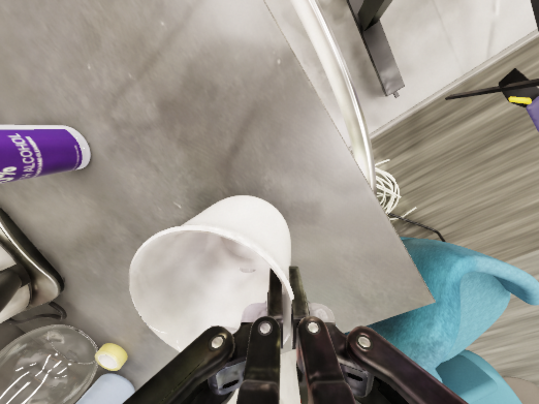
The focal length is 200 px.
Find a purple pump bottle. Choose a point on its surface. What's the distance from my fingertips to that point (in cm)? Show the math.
Where the fingertips would meet: pixel (284, 279), depth ≈ 12.8 cm
Purple pump bottle: pixel (52, 151), depth ≈ 18.7 cm
Forward = object depth - fingertip depth = 18.7 - 12.8 = 5.9 cm
Right of the fingertips ≈ -21.3 cm
Down from the fingertips ≈ -9.4 cm
Straight-line distance = √(forward² + right² + down²) = √(5.9² + (-21.3)² + (-9.4)²) = 24.0 cm
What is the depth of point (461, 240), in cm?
107.9
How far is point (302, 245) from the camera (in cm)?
22.9
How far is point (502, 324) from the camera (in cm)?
121.7
